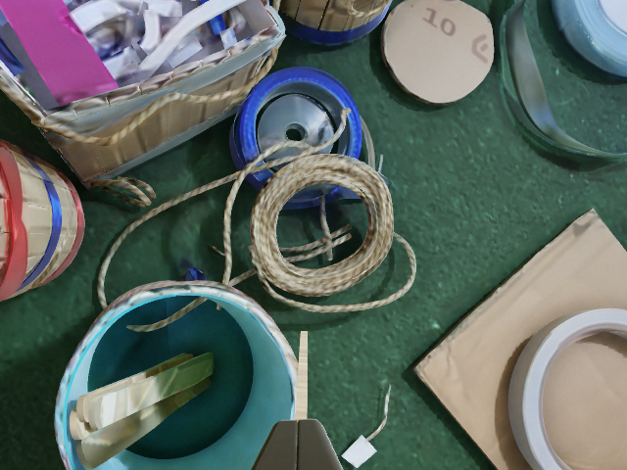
### Along the gripper's forward direction, how far do the fingertips have left to the wooden stick box @ 186,99? [cm] Use a full sentence.
The remaining forward travel before the fingers are even with the wooden stick box @ 186,99 is 16.1 cm.

### which way to nudge the arm for the brown twine coil @ 266,248, left or right
Use a full sentence.
For alignment with the brown twine coil @ 266,248, the direction of travel is left.

### how far from the white tape roll @ 524,374 are the gripper tips right now
[cm] Use a full sentence.
Measured at the fingertips, my distance to the white tape roll @ 524,374 is 26.9 cm.

### Is the wooden stick box @ 186,99 left or right of the robot hand? Use a full sentence.
Measured against the claw, the wooden stick box @ 186,99 lies left.

### Is the pointing axis of your fingers within 4 cm of the small cardboard disc @ 417,43?
No

### Please report the left/right offset of the brown cardboard square @ 507,323 from the gripper. [cm] Use a full sentence.
Seen from the wrist camera, the brown cardboard square @ 507,323 is offset from the fingertips by 10.5 cm to the right.

